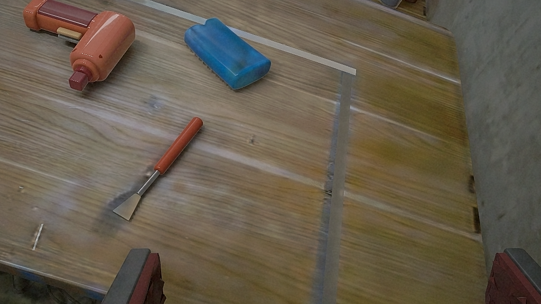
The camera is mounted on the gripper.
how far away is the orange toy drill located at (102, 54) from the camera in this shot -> 58.9 cm
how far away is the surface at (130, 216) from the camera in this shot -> 50.7 cm
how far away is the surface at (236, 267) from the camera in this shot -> 50.8 cm
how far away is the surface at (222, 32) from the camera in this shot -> 69.6 cm
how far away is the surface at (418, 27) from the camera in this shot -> 93.2 cm
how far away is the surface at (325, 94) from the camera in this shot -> 72.7 cm
